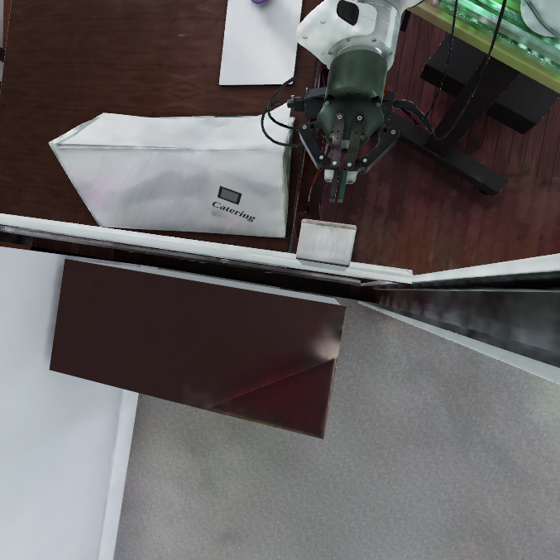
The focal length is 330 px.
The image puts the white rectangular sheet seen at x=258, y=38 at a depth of 0.877 m.
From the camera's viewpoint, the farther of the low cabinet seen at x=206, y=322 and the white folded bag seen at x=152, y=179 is the low cabinet.
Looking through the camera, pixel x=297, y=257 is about 0.436 m away.
